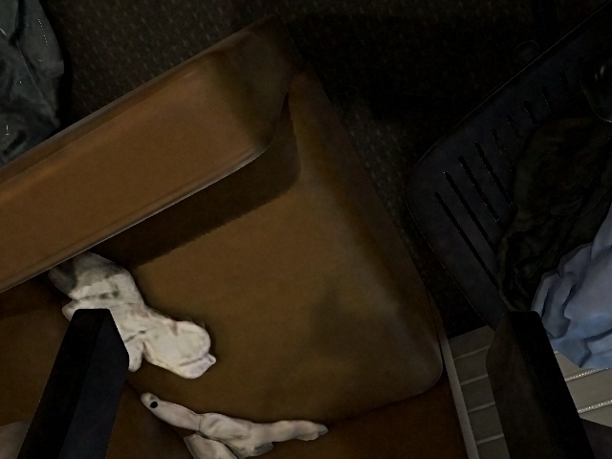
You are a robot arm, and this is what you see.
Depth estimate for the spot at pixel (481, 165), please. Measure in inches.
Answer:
28.0 inches.
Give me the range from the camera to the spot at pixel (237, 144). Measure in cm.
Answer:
49.4 centimetres.
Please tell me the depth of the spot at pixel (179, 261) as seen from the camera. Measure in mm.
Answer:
838 millimetres.
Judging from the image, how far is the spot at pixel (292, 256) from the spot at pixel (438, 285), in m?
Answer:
0.638 metres.
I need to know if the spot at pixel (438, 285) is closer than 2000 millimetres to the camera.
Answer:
Yes.
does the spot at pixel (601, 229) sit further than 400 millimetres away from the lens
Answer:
Yes.
